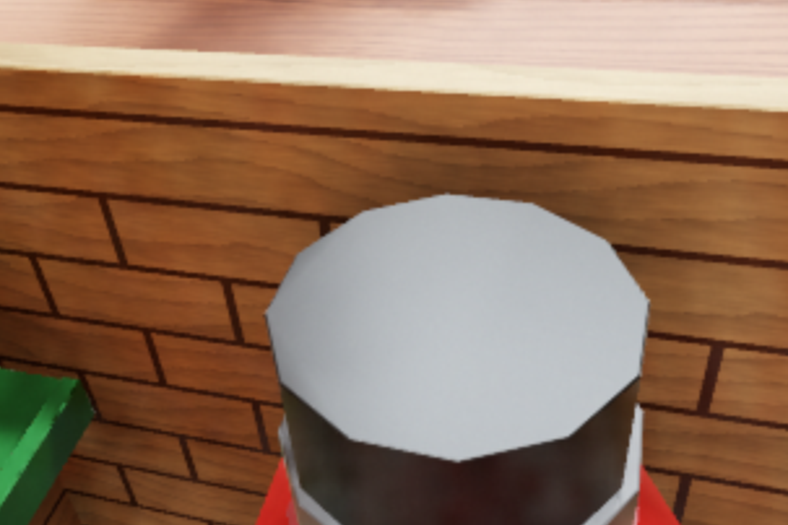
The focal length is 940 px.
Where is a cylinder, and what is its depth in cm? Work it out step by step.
Position in the image: (479, 318)
Endpoints: (286, 417), (644, 341)
Size in the image = sqrt((644 - 286)^2 + (417 - 341)^2) = 366 px
True size: about 3.0 cm
Depth = focal length * true size / size in the image = 940 * 3.0 / 366 = 7.7 cm
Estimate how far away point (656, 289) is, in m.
0.11
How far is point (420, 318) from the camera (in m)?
0.08
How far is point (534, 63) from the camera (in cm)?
36.5
